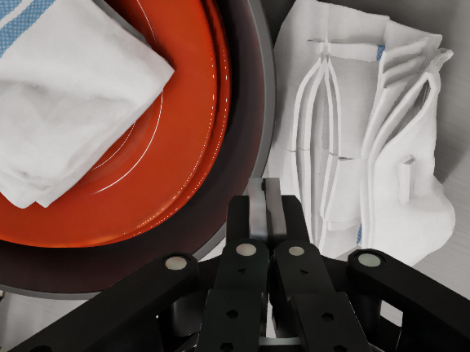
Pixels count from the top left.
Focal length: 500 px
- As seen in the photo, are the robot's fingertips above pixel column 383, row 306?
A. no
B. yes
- B.
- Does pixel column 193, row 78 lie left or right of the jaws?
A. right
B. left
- B.
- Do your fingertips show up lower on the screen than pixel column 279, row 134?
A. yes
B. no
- A.
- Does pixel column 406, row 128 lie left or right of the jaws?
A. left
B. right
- B.
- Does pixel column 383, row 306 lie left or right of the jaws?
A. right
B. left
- A.
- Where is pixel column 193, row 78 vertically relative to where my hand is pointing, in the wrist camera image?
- 0.4cm up
